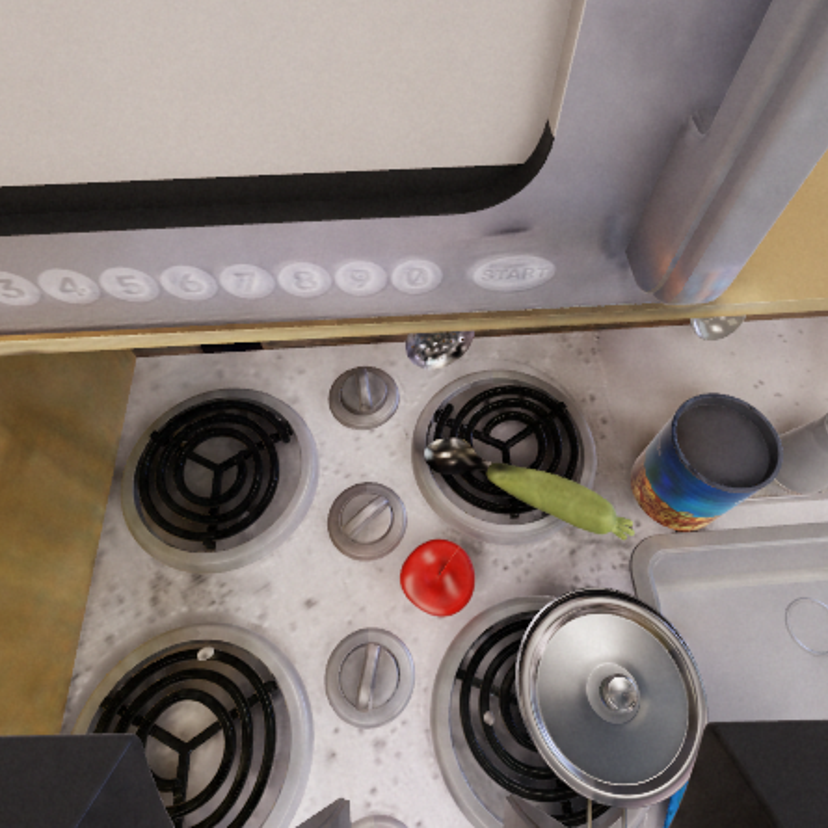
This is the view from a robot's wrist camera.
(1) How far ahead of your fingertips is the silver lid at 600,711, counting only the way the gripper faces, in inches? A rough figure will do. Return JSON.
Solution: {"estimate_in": 5}
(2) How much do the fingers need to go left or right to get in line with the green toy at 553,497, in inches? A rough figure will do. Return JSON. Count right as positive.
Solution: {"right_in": 3}
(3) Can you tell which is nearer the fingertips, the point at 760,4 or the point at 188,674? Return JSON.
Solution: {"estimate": "point at 760,4"}
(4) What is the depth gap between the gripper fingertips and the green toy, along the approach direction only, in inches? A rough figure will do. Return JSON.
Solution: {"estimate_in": 9}
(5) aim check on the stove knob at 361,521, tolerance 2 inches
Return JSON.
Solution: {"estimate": false}
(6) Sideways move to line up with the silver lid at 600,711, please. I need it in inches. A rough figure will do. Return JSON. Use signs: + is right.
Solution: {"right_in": 4}
